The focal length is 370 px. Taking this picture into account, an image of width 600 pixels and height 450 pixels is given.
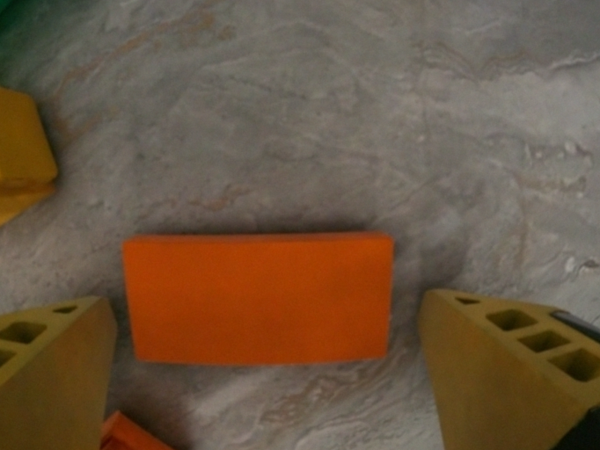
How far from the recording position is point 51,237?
9.3 centimetres

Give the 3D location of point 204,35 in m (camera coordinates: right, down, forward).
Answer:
(-0.025, -0.050, 0.088)

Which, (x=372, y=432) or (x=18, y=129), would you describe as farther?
(x=372, y=432)

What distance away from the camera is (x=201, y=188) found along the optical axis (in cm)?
9.4

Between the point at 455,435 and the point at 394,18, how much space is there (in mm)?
112

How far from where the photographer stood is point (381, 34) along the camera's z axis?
9.1 cm

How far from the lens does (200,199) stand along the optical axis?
0.095m

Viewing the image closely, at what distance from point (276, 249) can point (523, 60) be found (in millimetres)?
97

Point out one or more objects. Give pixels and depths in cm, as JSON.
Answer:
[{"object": "orange toy brick", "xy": [249, 300], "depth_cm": 8.5}]

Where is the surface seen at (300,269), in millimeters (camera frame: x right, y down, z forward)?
(0, 10, 84)

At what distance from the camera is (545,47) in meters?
0.095

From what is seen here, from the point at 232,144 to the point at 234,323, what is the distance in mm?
45

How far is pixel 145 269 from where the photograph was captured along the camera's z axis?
0.082m

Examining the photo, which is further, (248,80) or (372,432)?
(372,432)

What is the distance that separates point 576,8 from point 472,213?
0.302ft

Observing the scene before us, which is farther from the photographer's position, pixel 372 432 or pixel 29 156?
pixel 372 432

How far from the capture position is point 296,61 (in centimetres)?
9.1

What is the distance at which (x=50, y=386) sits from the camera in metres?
0.058
